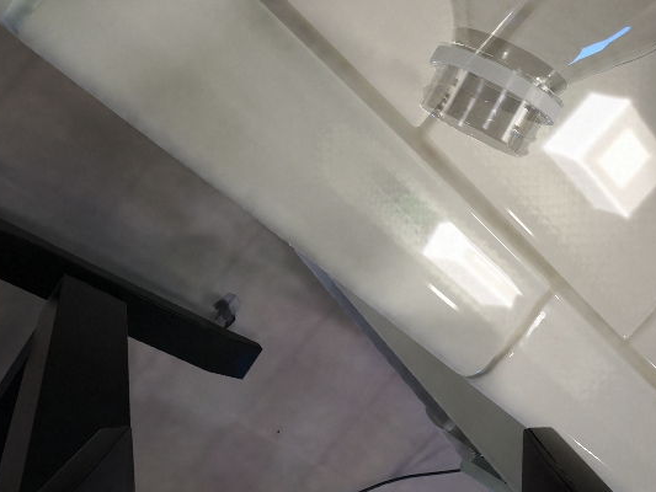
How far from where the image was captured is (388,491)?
1.452 m

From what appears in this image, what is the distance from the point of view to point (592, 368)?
20.9 cm

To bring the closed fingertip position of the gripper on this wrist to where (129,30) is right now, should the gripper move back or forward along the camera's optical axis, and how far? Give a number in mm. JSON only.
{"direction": "back", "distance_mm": 19}

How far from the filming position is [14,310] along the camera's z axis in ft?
3.465

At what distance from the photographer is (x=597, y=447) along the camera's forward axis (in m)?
0.220

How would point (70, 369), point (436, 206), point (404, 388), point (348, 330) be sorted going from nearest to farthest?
point (436, 206), point (70, 369), point (348, 330), point (404, 388)

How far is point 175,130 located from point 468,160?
0.256 ft

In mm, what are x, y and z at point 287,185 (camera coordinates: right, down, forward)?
(-10, -15, 153)

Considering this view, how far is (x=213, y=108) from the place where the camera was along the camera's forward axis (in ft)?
0.463

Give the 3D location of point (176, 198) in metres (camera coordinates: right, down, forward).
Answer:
(-0.259, -0.081, 1.071)

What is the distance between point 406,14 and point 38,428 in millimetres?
552

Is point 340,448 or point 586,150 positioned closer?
point 586,150

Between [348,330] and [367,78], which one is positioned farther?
[348,330]

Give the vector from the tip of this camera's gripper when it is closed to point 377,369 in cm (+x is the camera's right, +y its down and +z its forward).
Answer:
(10.5, 21.4, 117.2)

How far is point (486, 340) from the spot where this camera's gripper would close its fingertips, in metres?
0.065

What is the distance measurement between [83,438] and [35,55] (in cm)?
61.3

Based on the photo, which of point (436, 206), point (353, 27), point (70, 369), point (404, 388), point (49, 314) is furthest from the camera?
point (404, 388)

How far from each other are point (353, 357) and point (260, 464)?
0.303 m

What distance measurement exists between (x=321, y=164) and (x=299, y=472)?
130.8cm

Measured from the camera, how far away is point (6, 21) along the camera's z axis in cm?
12.7

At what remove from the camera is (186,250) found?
1.108 metres

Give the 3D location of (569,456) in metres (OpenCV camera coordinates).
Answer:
(0.046, 0.040, 0.118)

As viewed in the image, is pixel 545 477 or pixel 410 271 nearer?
pixel 545 477

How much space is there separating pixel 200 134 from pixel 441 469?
1478 mm

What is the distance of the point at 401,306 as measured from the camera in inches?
6.90

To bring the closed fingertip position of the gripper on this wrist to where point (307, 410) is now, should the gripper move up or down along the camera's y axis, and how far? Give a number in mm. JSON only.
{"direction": "down", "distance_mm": 295}

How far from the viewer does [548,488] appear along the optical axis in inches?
4.64
